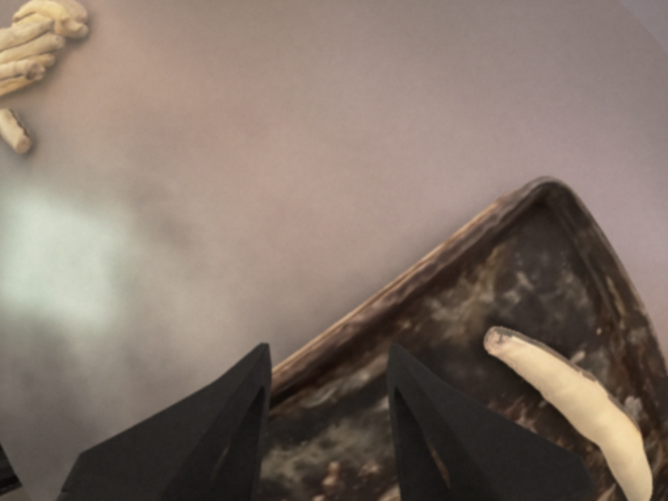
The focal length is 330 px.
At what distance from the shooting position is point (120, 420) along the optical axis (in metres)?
0.23

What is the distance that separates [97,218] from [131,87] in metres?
0.16

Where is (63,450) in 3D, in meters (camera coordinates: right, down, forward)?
(-0.276, 0.205, 0.213)

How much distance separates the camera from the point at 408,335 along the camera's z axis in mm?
197

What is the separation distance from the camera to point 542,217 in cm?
21.1

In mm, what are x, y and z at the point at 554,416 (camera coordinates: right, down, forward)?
(162, 122, 184)

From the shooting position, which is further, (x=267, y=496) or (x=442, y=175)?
(x=442, y=175)

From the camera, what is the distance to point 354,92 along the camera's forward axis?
28.9 centimetres

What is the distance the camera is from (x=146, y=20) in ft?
1.04

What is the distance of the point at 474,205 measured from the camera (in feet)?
0.88

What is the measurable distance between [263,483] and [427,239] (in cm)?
22.0

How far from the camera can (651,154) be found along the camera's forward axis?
292mm

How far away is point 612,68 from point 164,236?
628 mm

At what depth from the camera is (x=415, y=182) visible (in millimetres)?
271

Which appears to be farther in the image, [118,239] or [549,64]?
[549,64]

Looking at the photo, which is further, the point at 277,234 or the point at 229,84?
the point at 229,84

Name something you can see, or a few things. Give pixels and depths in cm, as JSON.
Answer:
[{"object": "white dough rope", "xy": [601, 426], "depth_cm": 16.0}]

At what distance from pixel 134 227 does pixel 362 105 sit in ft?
0.78
